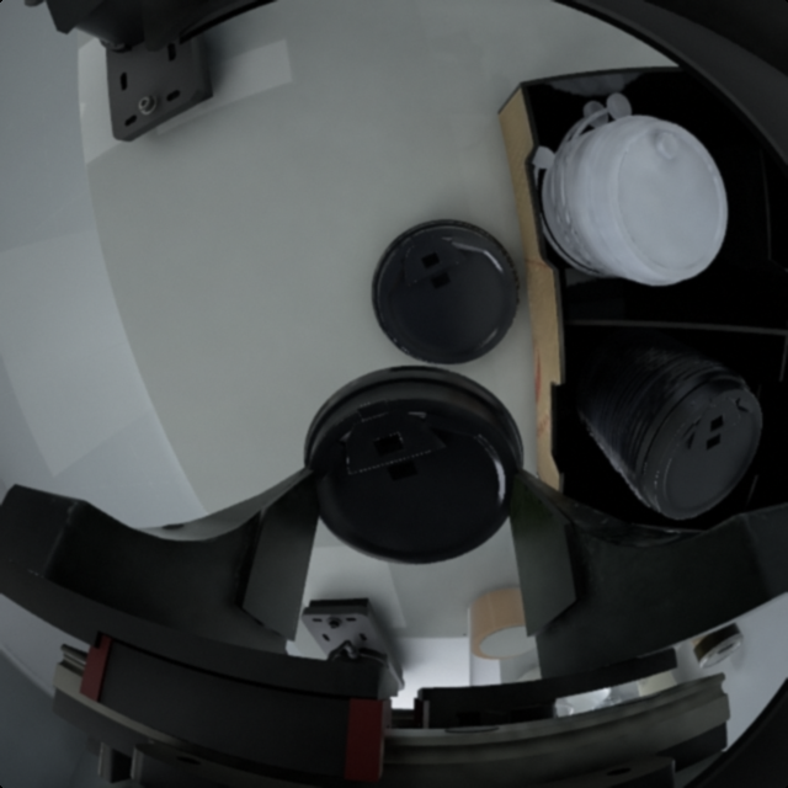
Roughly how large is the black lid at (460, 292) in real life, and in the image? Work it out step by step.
Actual span ≈ 8.7 cm
Opposite edges: (371, 292), (519, 292)
Apparent span = 519 - 371 = 148 px
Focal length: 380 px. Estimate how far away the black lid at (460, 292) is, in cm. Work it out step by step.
Depth = focal length * actual span / apparent span = 380 * 8.7 / 148 = 22.3 cm
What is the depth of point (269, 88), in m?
0.176
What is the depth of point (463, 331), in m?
0.220
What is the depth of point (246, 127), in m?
0.187
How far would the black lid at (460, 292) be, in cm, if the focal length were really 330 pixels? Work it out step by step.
Depth = focal length * actual span / apparent span = 330 * 8.7 / 148 = 19.4 cm
